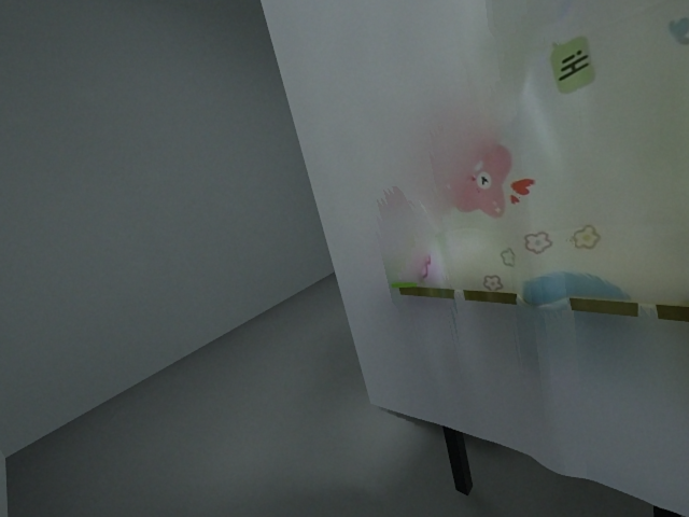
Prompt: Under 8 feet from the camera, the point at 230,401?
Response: yep

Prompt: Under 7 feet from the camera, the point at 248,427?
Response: yep

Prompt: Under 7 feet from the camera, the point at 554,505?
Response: yep

